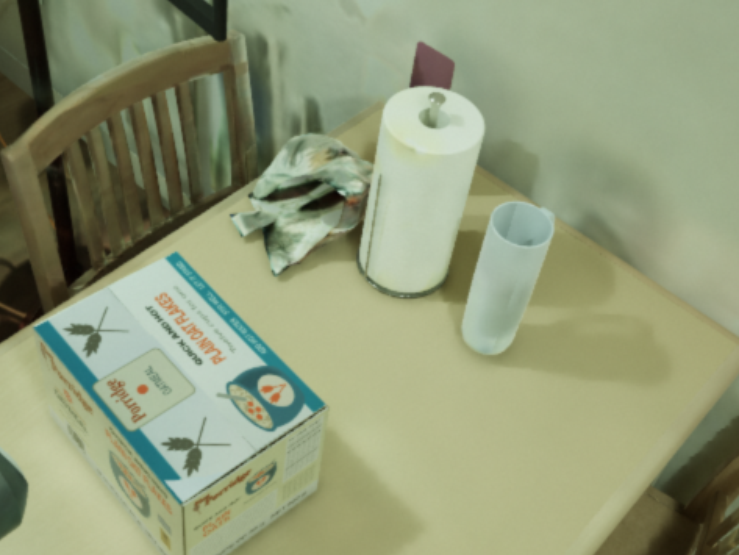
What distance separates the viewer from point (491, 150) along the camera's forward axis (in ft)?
5.61

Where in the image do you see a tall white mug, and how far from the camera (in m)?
(502, 277), 1.319 m

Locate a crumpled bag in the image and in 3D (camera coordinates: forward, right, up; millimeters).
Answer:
[299, 200], at (1622, -111, 121)

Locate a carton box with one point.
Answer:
(171, 340)

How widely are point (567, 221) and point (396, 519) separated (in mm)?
627

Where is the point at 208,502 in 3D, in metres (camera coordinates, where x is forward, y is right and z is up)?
(1.092, -0.171, -0.238)

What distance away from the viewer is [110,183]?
1695 millimetres

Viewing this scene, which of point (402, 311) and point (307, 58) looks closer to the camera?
point (402, 311)

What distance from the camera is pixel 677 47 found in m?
1.36

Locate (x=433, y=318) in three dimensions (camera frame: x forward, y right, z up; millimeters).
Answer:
(1500, 94, -59)

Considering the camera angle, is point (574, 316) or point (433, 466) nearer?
point (433, 466)

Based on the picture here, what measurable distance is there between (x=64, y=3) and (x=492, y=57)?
50.93 inches

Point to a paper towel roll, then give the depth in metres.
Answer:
[405,250], 1.443 metres

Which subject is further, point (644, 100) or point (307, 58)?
point (307, 58)

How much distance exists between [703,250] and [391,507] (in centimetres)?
61.1

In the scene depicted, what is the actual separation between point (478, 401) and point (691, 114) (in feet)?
1.60

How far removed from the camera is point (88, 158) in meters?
2.72

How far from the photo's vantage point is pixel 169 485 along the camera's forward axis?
1067mm

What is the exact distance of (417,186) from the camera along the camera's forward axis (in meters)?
1.35

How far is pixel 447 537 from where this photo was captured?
1273 mm

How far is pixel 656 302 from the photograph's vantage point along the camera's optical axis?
5.153 feet
